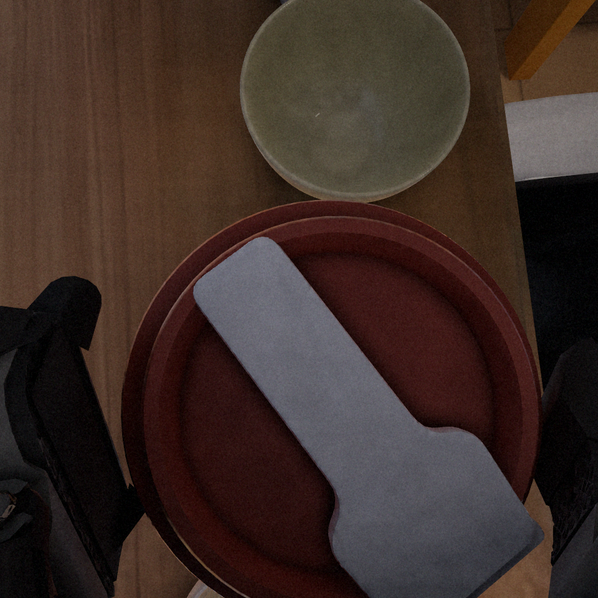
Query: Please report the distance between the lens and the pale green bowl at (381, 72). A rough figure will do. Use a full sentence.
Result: Looking through the camera, the pale green bowl at (381, 72) is about 11 in away.
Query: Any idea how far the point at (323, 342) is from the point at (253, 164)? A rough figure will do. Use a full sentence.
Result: The point at (323, 342) and the point at (253, 164) are 9 in apart.
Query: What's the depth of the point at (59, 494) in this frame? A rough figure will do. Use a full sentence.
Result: From the viewpoint of this photo, the point at (59, 494) is 3 in away.
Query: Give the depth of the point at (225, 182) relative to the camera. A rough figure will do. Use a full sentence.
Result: The z-distance from the camera to the point at (225, 182) is 12 in.
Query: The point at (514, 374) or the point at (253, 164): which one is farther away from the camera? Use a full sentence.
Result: In this photo, of the point at (514, 374) and the point at (253, 164), the more distant one is the point at (253, 164).
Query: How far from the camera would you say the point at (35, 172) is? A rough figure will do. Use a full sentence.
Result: The distance from the camera to the point at (35, 172) is 12 in.
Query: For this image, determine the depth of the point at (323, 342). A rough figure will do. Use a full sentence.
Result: The distance from the camera to the point at (323, 342) comes out to 3 in.
